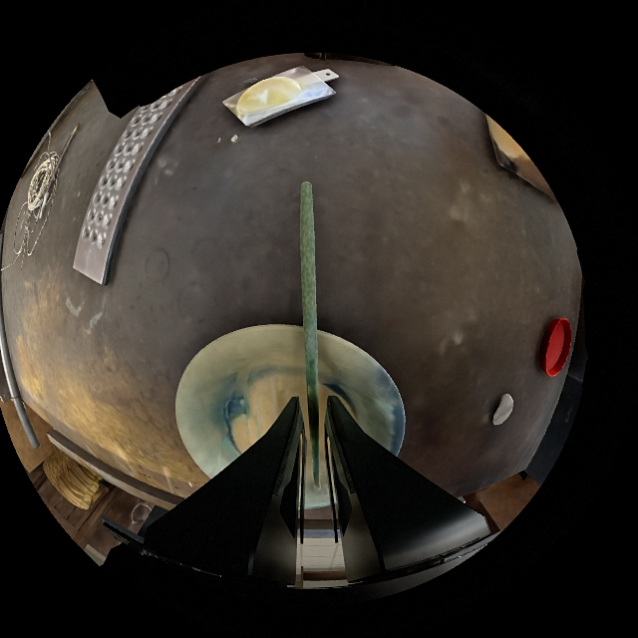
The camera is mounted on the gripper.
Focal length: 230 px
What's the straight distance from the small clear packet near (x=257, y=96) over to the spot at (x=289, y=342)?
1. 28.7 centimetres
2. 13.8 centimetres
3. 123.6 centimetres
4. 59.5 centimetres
2
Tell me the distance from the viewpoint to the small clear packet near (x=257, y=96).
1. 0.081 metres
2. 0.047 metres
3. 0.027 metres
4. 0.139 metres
1
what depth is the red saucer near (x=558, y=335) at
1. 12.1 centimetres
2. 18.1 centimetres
1
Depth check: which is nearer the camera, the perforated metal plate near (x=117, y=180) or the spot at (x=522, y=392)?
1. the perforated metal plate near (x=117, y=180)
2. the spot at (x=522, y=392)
1
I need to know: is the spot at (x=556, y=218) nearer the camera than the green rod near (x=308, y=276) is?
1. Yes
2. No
2
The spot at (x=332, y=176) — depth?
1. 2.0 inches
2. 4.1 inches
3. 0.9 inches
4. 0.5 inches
2
